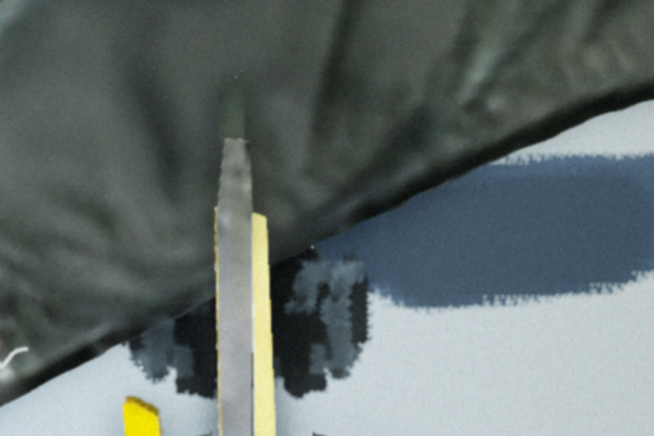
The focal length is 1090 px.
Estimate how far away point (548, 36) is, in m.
0.248
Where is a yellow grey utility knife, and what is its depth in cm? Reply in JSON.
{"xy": [246, 418], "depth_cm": 25.6}
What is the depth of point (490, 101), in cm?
25.0
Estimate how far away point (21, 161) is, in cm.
24.8
